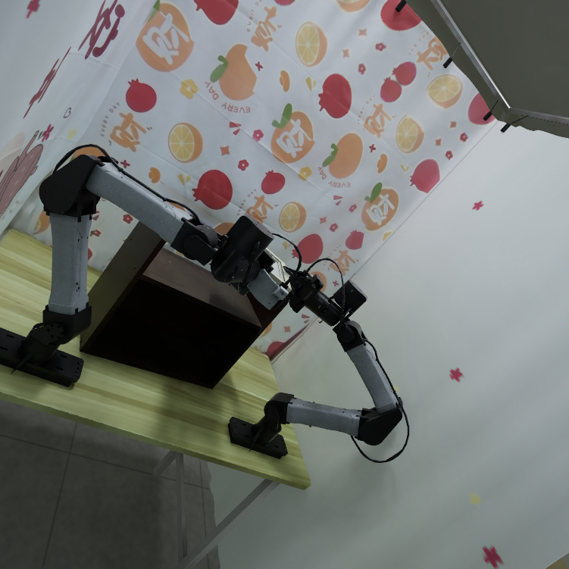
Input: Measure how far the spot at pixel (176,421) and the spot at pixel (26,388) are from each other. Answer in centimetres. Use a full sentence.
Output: The vector from the spot at pixel (176,421) to the spot at pixel (26,388) has a length of 34.8 cm.
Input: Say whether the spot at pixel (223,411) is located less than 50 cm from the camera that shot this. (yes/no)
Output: no
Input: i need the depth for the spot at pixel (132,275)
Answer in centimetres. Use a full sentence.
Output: Seen from the camera, the spot at pixel (132,275) lies at a depth of 91.7 cm.
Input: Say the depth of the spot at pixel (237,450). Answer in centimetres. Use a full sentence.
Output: The spot at pixel (237,450) appears at a camera distance of 107.8 cm.
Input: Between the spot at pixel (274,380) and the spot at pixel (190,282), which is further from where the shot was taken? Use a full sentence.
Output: Out of the spot at pixel (190,282) and the spot at pixel (274,380), the one further from the camera is the spot at pixel (274,380).
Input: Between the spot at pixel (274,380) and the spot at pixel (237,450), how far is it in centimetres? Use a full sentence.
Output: The distance of the spot at pixel (237,450) from the spot at pixel (274,380) is about 47.2 cm.
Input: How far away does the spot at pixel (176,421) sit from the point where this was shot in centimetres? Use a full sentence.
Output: The spot at pixel (176,421) appears at a camera distance of 100.6 cm.
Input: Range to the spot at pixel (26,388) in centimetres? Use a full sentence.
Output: The range from the camera to the spot at pixel (26,388) is 79.7 cm.
